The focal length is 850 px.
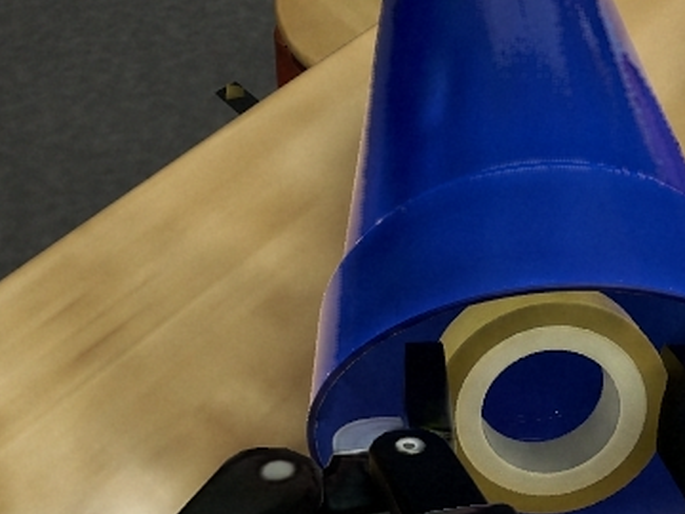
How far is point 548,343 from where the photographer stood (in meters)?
0.15

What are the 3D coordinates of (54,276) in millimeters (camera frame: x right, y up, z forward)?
(-80, -6, 241)

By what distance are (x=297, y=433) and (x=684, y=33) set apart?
0.654 ft

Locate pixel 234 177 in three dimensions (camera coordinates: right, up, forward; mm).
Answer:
(-32, 24, 261)

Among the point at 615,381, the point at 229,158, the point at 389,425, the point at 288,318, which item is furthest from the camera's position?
the point at 229,158

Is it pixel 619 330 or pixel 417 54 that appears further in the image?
pixel 417 54

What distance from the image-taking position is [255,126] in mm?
275

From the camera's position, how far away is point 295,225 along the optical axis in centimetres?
24.8

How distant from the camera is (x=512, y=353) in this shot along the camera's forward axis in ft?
0.51

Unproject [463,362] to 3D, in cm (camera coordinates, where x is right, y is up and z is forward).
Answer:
(2.2, -2.0, 15.5)

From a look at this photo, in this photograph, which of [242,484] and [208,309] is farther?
[208,309]

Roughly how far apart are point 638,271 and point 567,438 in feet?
0.20

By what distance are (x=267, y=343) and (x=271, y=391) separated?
0.047 feet

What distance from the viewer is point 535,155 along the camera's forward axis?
0.15m

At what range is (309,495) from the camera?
10.9 centimetres

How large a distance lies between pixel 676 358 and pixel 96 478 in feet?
0.44

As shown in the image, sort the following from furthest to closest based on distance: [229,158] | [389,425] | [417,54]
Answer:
1. [229,158]
2. [417,54]
3. [389,425]

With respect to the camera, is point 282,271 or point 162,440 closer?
point 162,440

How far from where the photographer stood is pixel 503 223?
0.13 metres

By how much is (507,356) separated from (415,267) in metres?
0.03

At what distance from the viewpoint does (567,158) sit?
14.5 cm

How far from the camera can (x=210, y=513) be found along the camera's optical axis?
0.339 feet

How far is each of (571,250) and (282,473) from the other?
2.10 inches
